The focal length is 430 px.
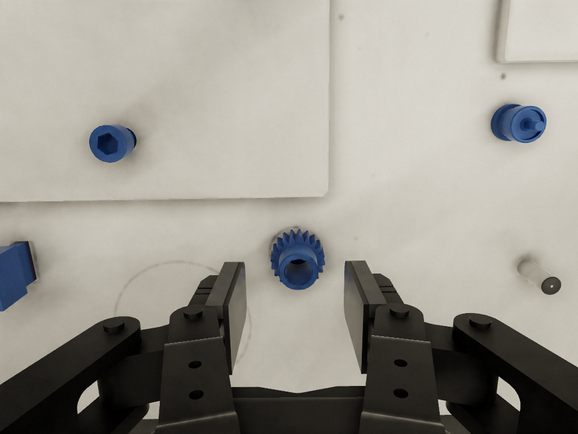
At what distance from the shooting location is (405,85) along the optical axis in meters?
0.167

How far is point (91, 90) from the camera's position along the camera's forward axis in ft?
0.507

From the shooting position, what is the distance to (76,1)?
5.78 inches

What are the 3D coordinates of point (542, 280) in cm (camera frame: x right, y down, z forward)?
(10.0, 2.5, 17.0)

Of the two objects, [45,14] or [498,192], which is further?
[498,192]

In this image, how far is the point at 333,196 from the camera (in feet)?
0.588

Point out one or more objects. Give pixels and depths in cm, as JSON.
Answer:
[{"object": "blue stepped cylinder", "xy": [504, 120], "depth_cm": 16.1}, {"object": "small blue gear", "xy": [312, 250], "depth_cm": 17.5}, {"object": "blue cylindrical fastener", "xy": [119, 138], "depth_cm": 14.5}]

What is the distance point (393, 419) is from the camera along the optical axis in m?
0.065

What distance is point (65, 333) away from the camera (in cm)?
19.6

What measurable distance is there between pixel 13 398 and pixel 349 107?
13.9 centimetres

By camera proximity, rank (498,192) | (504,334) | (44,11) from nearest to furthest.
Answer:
(504,334)
(44,11)
(498,192)

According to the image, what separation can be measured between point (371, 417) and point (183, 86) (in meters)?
0.128

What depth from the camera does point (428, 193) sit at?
179 millimetres

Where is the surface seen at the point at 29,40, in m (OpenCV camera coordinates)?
(-0.090, -0.061, 0.150)

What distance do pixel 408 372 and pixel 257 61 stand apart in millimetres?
115

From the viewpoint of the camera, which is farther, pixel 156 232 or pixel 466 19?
pixel 156 232

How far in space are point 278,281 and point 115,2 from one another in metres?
0.122

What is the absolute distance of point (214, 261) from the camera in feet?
0.614
